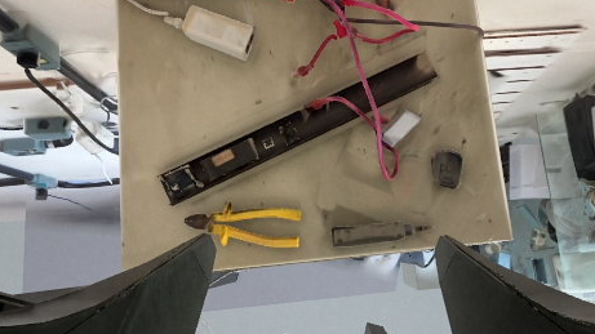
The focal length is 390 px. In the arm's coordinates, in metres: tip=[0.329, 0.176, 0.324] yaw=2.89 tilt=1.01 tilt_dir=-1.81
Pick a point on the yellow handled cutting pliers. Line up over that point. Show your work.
Yellow handled cutting pliers: pixel (248, 236)
Going straight down, the gripper lands at: (336, 247)
Gap right in the image ≈ -0.119 m
Gap up in the image ≈ 0.014 m
Image right, in the arm's axes = (cos(yaw), sin(yaw)) = (cos(2.89), sin(2.89)) = (-0.969, 0.249)
Image up, in the arm's axes = (-sin(yaw), cos(yaw)) = (-0.249, -0.969)
Move = gap right × image right + gap up × image up = -0.119 × (-0.969, 0.249) + 0.014 × (-0.249, -0.969) = (0.112, -0.043) m
Goal = tip + move = (0.329, 0.176) + (0.112, -0.043) = (0.441, 0.133) m
Length of the move = √(0.112² + (-0.043)²) = 0.120 m
Lined up before the move (within 0.02 m)? 0.120 ≥ 0.02, so no
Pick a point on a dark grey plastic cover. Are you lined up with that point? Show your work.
Dark grey plastic cover: pixel (443, 168)
Going straight down, the gripper lands at: (336, 247)
Gap right in the image ≈ 0.154 m
Gap up in the image ≈ 0.114 m
Image right, in the arm's axes = (cos(yaw), sin(yaw)) = (cos(2.89), sin(2.89)) = (-0.969, 0.249)
Image up, in the arm's axes = (-sin(yaw), cos(yaw)) = (-0.249, -0.969)
Move = gap right × image right + gap up × image up = 0.154 × (-0.969, 0.249) + 0.114 × (-0.249, -0.969) = (-0.178, -0.072) m
Goal = tip + move = (0.329, 0.176) + (-0.178, -0.072) = (0.151, 0.104) m
Length of the move = √((-0.178)² + (-0.072)²) = 0.192 m
Lined up (within 0.02 m)? 0.192 ≥ 0.02, so no
